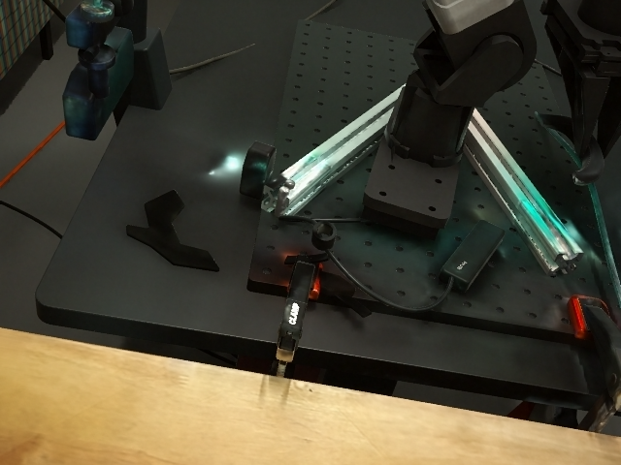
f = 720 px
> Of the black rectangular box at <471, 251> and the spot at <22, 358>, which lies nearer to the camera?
The spot at <22, 358>.
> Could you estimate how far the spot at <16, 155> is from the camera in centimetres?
177.0 cm.
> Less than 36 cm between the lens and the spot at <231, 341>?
Nope.
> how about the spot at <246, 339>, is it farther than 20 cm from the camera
Yep.
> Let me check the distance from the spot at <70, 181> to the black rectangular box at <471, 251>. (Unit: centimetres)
136.3 cm.
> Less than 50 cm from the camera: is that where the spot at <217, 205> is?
Nope.
